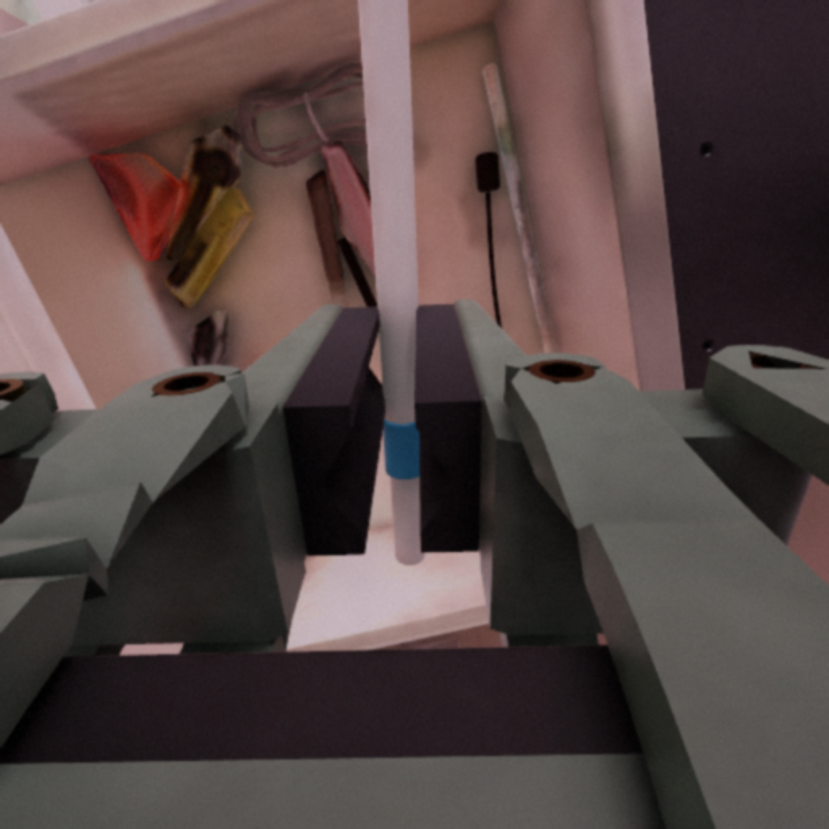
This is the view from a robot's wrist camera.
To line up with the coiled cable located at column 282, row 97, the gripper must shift left.
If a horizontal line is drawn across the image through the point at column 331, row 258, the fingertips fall below it.
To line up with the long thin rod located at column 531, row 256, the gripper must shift right.
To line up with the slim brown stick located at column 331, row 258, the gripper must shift left.
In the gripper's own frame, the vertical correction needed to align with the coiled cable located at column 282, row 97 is 0.07 meters up.
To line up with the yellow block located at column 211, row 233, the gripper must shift left.
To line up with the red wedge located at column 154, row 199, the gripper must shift left.
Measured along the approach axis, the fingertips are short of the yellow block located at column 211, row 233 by 0.17 meters.
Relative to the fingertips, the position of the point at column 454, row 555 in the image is lower.
